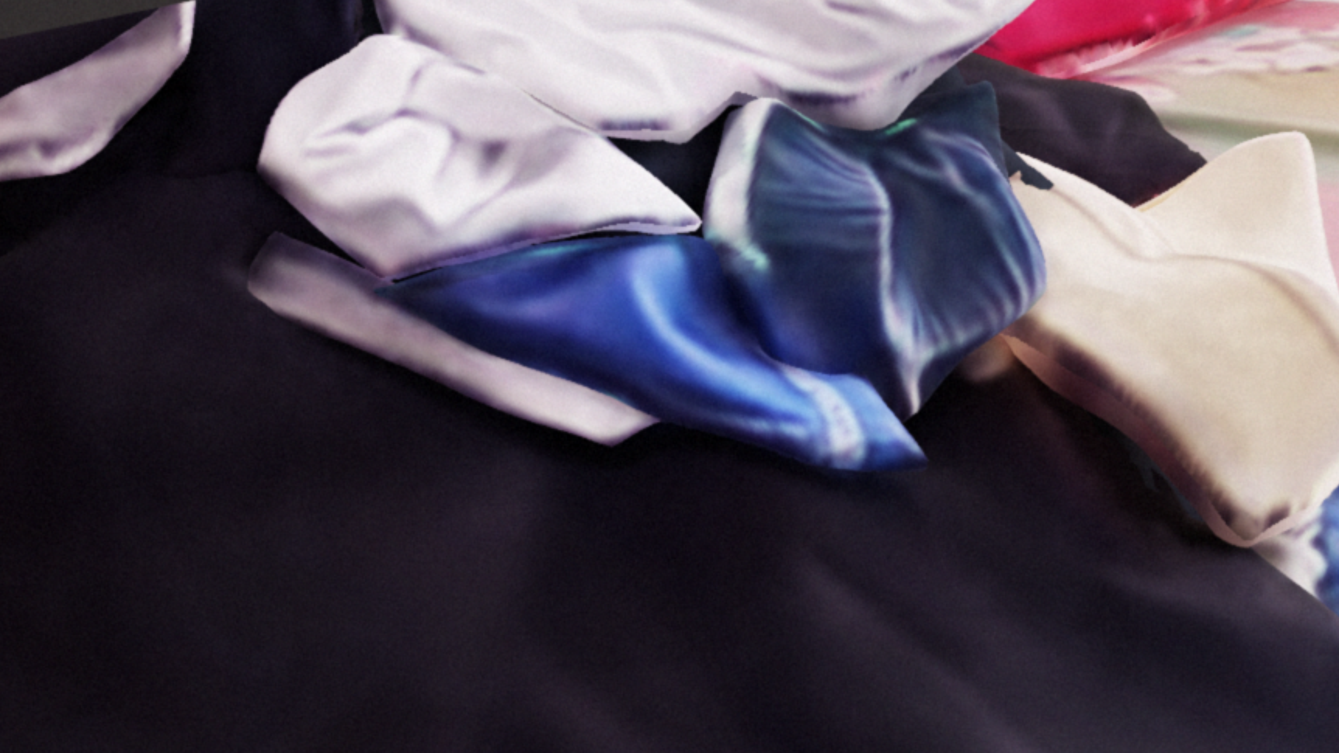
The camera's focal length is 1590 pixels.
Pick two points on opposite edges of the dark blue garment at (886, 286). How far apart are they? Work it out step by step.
Physical size ≈ 7.2 cm
Edge pixels: (838, 127), (922, 406)
Apparent size = sqrt((922 - 838)^2 + (406 - 127)^2) = 291 px
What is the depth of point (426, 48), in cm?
34.1
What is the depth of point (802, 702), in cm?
31.4
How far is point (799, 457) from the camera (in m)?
0.347
